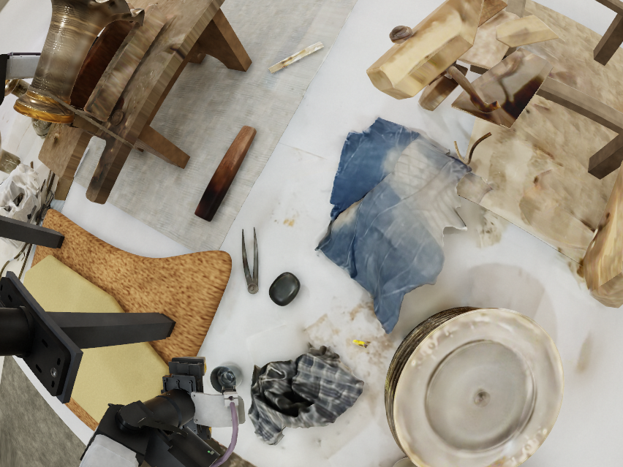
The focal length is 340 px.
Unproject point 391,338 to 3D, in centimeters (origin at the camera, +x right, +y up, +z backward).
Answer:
(15.6, -19.9, -61.3)

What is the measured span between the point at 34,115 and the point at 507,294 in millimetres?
925

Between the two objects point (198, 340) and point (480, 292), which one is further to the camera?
point (198, 340)

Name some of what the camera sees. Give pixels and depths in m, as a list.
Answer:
- checked cloth (273, 386): 0.590 m
- blue denim cloth (375, 179): 0.675 m
- curved reddish-brown bar (224, 178): 0.705 m
- low wooden work bench (130, 58): 0.513 m
- metallic fluted vase (64, 38): 0.385 m

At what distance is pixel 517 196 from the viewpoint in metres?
0.61

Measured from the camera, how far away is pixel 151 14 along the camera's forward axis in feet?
1.63

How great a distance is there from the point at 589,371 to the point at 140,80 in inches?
43.44

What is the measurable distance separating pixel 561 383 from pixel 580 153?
51.7 cm

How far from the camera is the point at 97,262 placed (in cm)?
72.3

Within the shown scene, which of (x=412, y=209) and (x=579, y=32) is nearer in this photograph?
(x=412, y=209)

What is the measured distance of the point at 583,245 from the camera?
22.03 inches

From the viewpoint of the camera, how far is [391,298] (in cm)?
56.0

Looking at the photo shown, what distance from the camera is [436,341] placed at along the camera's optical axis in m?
0.46

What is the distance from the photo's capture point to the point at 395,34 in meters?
0.38

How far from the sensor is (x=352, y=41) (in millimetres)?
757

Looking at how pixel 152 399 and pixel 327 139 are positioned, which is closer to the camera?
pixel 152 399

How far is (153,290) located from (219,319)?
6.41 inches

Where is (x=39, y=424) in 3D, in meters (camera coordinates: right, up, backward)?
(-0.903, -0.649, -0.733)
